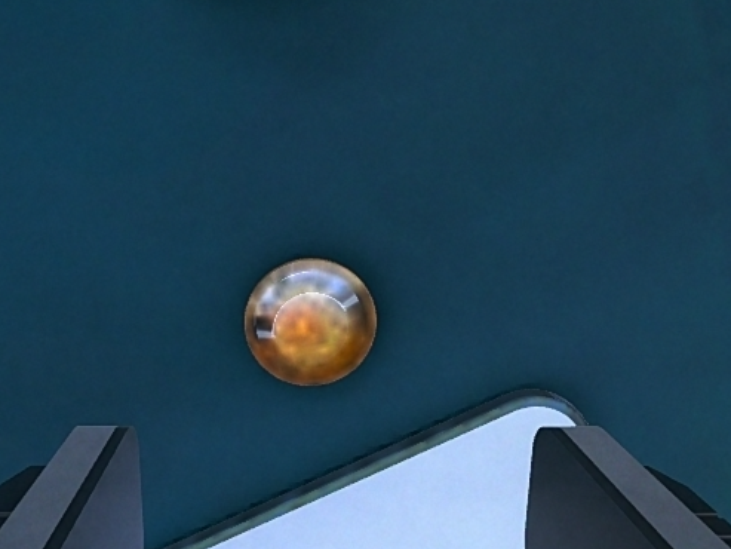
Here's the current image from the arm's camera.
The three-part move needed to put the fingertips on the glossy amber-brown disc is 0.1 inches to the left, 0.0 inches up and 2.6 inches forward.
Projected onto the approach axis, the distance from the fingertips to the spot at (335,217) comes to 3.0 inches.
In the photo, the spot at (246,414) is found to the left of the gripper.
Aligning the claw with the spot at (132,189) in the gripper frame takes 1.6 inches to the left and 1.3 inches up.
Along the tool axis, the spot at (132,189) sits beyond the tool tip by 3.0 inches.
Measured in the wrist cam image, the spot at (335,217)'s vertical distance from the end effector's aim line is 1.1 inches up.
